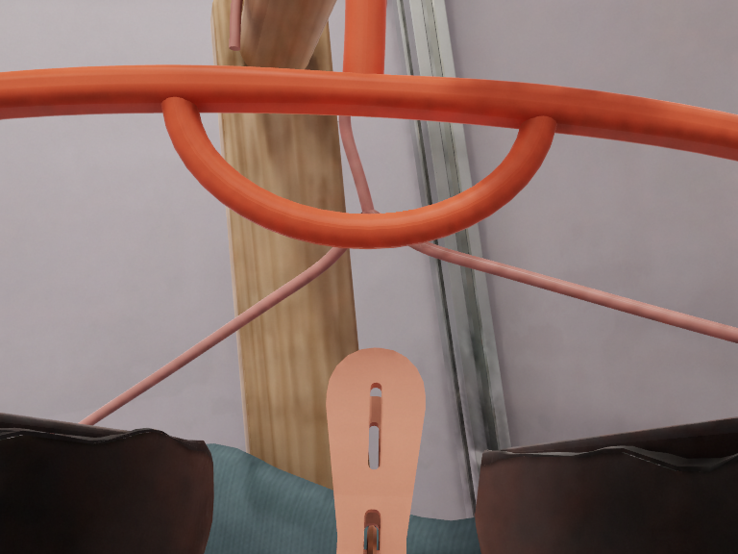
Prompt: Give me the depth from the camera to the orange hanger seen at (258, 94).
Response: 9.6 cm

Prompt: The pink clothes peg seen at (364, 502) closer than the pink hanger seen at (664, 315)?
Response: yes

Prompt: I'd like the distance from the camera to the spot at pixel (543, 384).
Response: 40.2 cm

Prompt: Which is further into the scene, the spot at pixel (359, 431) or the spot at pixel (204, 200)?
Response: the spot at pixel (204, 200)

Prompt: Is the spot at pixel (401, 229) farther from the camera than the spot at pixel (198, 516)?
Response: yes

